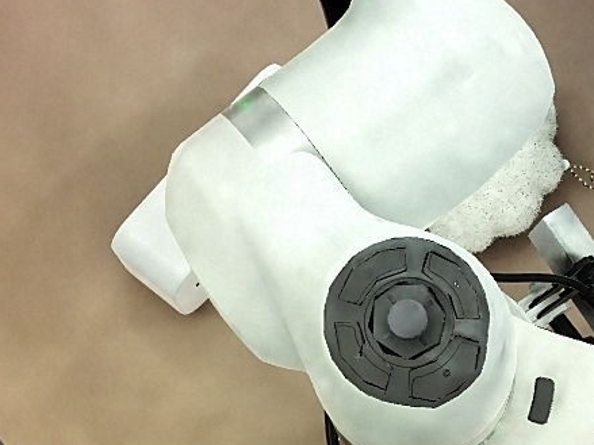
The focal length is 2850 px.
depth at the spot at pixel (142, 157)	1.61 m.
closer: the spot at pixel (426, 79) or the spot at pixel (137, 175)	The spot at pixel (426, 79).
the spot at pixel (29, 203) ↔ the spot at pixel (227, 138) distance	0.41 m.
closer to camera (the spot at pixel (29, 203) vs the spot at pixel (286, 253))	The spot at pixel (286, 253).
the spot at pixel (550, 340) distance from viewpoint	1.31 m.
